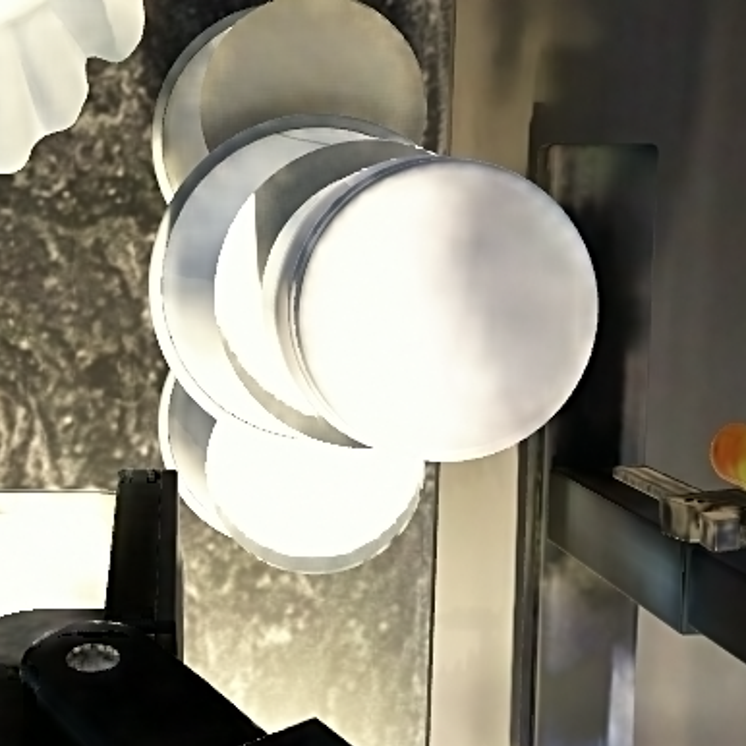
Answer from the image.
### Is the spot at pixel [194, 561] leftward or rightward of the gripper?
left

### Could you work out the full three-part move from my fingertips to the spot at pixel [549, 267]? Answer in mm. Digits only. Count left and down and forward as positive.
(-18, -15, 51)

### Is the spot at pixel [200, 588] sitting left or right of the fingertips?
left

